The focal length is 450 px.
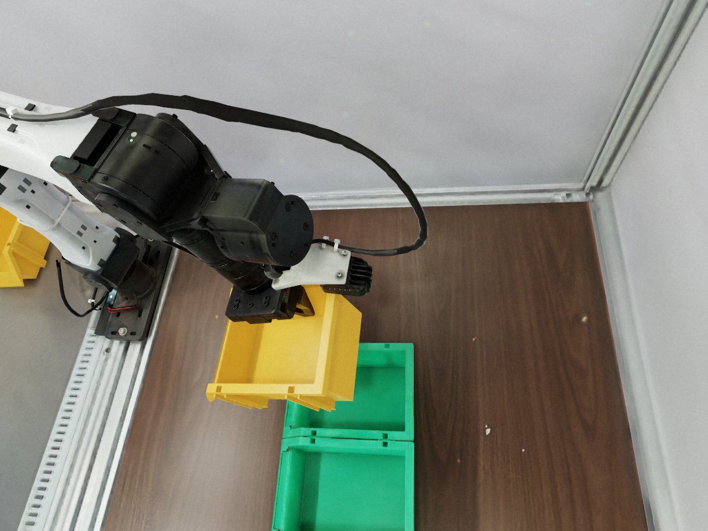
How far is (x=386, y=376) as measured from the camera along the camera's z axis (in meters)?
0.657

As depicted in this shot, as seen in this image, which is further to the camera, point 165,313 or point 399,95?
point 165,313

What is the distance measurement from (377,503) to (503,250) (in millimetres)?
411

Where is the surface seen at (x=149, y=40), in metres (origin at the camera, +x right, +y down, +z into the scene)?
(-0.273, -0.301, 0.606)

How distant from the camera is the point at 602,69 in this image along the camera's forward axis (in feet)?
1.961

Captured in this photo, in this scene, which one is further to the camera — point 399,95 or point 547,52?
point 399,95

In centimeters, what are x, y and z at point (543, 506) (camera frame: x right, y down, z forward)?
(23.4, 29.7, 55.7)

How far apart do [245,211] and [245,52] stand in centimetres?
38.8

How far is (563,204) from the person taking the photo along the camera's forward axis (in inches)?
28.97

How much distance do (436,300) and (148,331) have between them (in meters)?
0.480

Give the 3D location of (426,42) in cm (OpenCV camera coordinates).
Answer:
(9.3, -28.5, 58.0)

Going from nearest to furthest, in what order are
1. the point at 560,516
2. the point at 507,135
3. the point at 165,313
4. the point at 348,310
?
the point at 348,310 → the point at 560,516 → the point at 507,135 → the point at 165,313

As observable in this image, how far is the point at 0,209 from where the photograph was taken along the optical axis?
2.918 feet

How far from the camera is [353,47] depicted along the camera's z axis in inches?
23.39

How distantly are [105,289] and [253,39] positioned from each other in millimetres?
428

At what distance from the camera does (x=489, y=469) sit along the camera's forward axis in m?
0.585

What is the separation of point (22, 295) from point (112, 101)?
696 millimetres

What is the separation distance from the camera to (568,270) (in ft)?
2.248

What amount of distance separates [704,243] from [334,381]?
42.2 centimetres

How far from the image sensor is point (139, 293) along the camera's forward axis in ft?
2.491

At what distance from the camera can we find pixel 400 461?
0.604m

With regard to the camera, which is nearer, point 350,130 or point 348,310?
point 348,310

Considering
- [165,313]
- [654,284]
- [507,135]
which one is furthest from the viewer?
[165,313]
